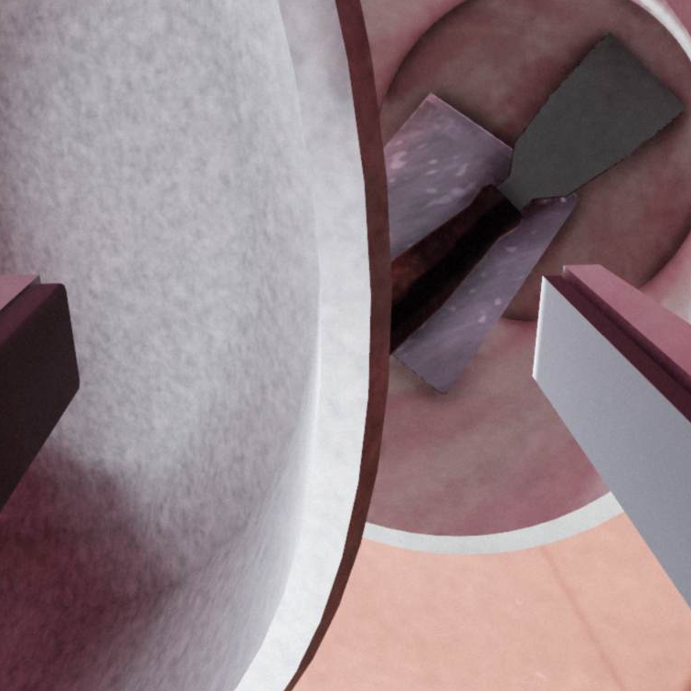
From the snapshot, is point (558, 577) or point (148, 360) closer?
point (148, 360)

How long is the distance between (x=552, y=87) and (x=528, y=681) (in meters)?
0.377

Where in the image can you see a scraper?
(603, 86)

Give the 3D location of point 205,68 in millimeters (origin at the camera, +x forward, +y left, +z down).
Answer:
(160, 30, -59)

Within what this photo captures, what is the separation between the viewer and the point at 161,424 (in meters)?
0.204

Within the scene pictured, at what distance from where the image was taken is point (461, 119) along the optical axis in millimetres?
377

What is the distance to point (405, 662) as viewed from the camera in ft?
1.799

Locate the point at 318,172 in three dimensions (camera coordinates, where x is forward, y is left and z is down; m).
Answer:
(0.090, 0.003, -0.021)

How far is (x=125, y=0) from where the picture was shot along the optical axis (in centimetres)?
16.3

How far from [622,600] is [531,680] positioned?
0.097 metres

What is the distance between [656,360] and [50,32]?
0.544 ft

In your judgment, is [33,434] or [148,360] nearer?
[33,434]

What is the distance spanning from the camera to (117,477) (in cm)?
22.0

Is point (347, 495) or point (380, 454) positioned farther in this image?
point (380, 454)

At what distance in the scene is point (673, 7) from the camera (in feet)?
0.565

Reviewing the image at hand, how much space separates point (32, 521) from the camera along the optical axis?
0.236 metres

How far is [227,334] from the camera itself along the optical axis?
0.182m
